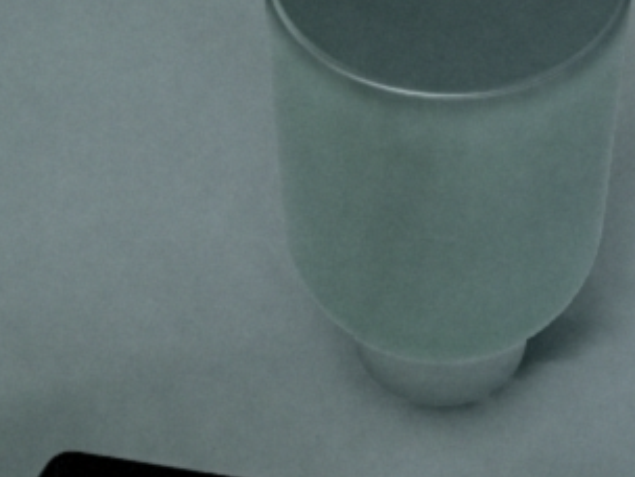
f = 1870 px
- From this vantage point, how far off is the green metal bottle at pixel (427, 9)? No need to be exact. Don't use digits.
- thirty-five centimetres
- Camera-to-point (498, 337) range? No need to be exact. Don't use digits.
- forty centimetres
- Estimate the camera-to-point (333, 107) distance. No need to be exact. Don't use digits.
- thirty-five centimetres
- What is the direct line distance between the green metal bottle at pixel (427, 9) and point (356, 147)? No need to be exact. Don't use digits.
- three centimetres
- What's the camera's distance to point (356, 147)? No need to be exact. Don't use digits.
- thirty-five centimetres
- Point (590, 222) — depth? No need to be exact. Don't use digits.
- thirty-nine centimetres
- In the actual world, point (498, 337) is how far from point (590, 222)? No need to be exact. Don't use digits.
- three centimetres
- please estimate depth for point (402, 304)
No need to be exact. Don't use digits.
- thirty-nine centimetres
